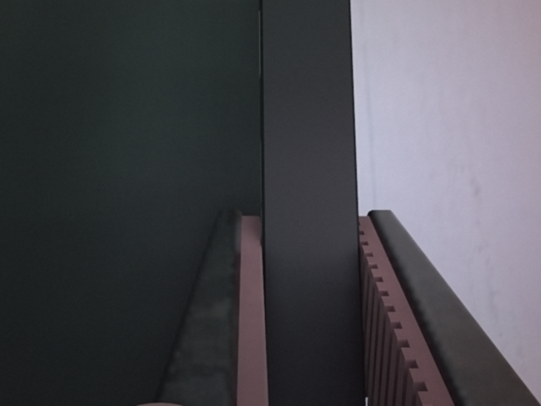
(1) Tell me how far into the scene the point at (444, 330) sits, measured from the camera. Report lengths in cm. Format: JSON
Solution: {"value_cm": 7.9}
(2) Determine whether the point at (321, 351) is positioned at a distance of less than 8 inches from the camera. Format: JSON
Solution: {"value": true}
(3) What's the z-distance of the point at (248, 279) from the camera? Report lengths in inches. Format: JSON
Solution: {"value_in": 3.6}
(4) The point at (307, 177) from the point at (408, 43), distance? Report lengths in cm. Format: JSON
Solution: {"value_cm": 29.9}
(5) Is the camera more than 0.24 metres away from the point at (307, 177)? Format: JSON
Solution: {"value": false}
